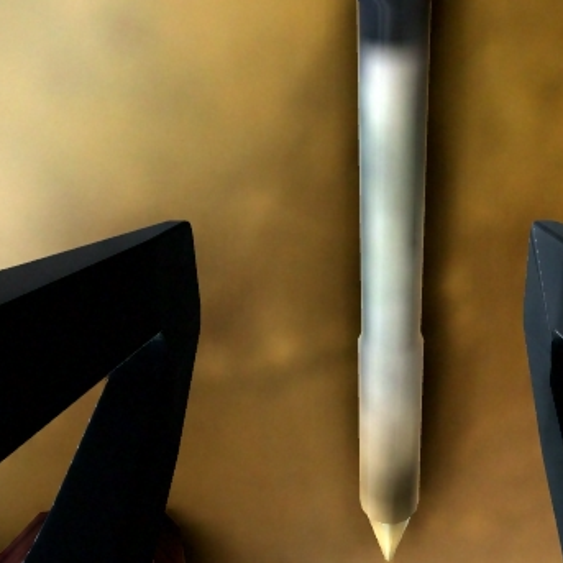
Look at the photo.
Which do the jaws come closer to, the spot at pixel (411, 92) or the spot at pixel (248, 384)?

spot at pixel (411, 92)

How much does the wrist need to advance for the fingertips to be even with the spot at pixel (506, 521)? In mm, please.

19

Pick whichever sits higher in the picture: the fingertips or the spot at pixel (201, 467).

the fingertips

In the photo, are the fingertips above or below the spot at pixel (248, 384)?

above

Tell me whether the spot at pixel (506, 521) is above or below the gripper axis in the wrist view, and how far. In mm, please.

down: 63

